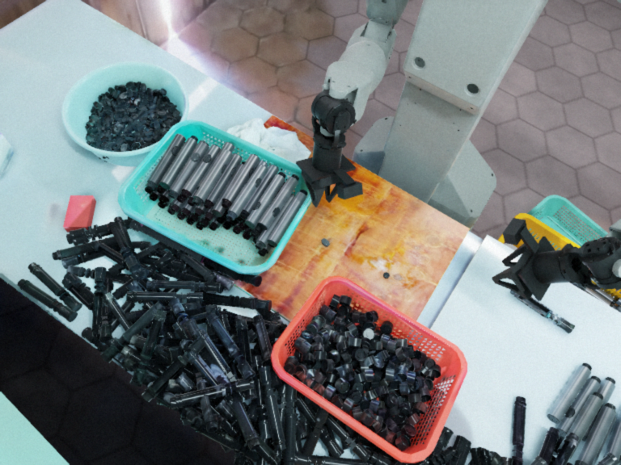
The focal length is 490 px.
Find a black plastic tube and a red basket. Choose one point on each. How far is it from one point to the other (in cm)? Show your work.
Black plastic tube: at (264, 399), depth ≈ 92.2 cm
Red basket: at (331, 285), depth ≈ 104.9 cm
Gap in the image plane ≈ 23.8 cm
Depth gap = 104.9 - 92.2 = 12.7 cm
Total distance = sqrt(gap in the image plane^2 + depth gap^2) = sqrt(23.8^2 + 12.7^2) = 27.0 cm
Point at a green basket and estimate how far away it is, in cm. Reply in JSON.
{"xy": [550, 210], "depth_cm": 205.3}
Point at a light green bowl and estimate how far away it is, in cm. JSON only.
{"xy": [138, 72], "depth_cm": 131.6}
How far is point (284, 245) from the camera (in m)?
1.06
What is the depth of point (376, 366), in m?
0.98
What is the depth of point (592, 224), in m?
1.95
